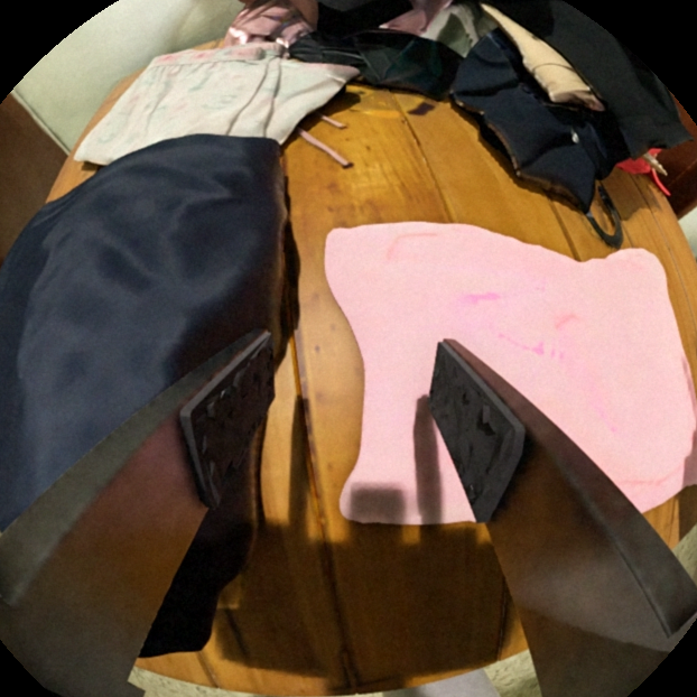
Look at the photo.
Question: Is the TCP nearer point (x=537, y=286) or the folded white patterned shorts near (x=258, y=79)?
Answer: Point (x=537, y=286)

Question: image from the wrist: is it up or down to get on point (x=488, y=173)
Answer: Up

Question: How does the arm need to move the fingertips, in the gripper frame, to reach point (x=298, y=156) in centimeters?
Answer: Left 3.9 centimeters / up 11.2 centimeters / forward 12.5 centimeters

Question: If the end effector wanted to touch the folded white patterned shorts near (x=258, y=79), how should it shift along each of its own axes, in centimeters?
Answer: Left 8.0 centimeters / up 20.4 centimeters / forward 14.5 centimeters

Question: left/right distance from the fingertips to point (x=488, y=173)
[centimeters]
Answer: Right 9.8 centimeters

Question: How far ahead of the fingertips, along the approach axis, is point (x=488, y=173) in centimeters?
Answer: 12.7 centimeters

